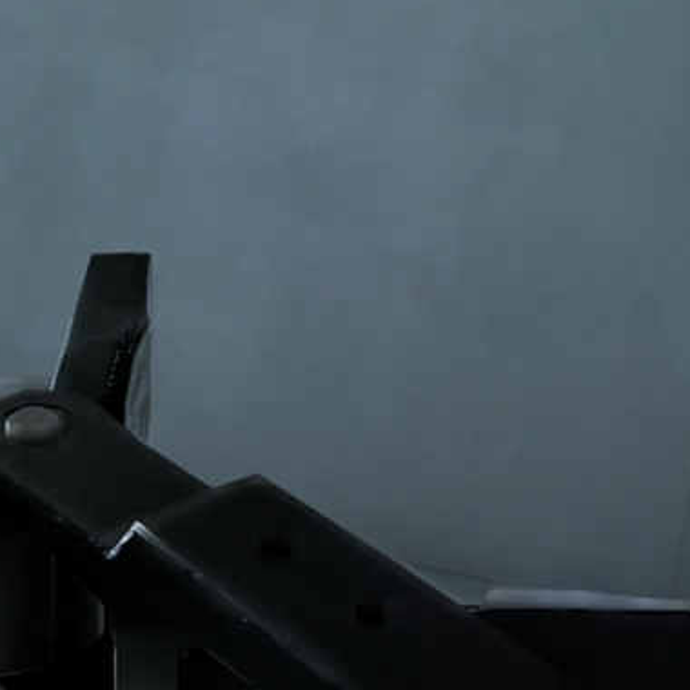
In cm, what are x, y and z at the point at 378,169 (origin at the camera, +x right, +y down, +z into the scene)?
(1.2, -6.1, 47.9)

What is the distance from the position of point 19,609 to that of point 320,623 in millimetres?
37

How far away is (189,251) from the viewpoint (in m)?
0.461

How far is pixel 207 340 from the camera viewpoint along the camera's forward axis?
46.5 centimetres

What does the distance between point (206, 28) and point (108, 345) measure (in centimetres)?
34.5

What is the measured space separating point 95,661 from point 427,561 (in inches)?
15.01

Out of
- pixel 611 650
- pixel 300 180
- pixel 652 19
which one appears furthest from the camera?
pixel 652 19

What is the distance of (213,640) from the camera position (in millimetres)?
91

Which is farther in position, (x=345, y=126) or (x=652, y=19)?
(x=652, y=19)

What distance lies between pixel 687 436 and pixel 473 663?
45.6 centimetres

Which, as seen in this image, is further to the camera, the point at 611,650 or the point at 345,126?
the point at 345,126

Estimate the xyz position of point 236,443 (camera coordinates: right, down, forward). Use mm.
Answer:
(-37, 33, 471)

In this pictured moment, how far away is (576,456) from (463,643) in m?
0.432

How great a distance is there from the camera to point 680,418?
52.4cm

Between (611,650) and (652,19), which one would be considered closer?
(611,650)

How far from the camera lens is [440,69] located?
483 mm

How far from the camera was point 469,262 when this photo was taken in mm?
492

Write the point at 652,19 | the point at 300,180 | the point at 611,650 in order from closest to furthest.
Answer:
the point at 611,650, the point at 300,180, the point at 652,19

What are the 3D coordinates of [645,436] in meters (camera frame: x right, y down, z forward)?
(0.109, 0.033, 0.520)

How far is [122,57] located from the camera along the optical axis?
0.449 meters

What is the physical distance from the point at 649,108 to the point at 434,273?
10.3cm

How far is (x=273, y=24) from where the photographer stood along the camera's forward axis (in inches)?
18.25

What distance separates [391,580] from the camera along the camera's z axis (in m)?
0.091
